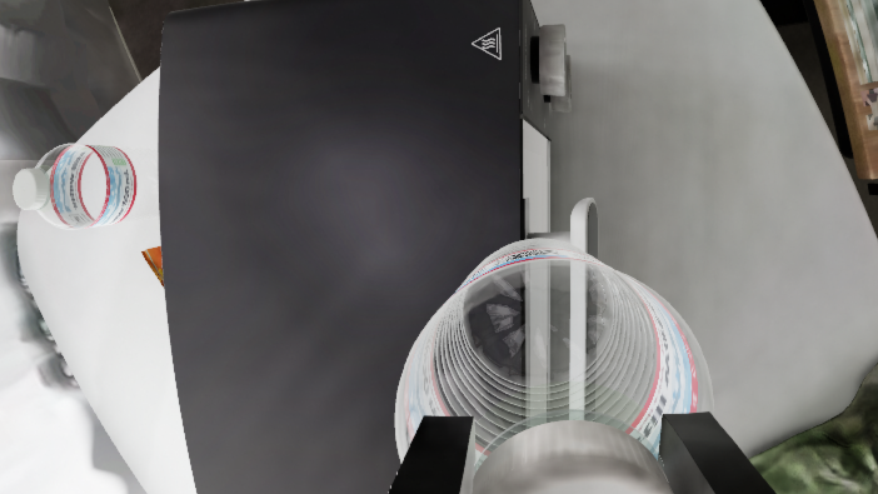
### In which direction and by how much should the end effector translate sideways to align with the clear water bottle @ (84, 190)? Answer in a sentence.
The lateral offset of the clear water bottle @ (84, 190) from the gripper fingertips is 30.4 cm to the left.

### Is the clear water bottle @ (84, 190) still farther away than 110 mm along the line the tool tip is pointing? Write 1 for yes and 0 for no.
1

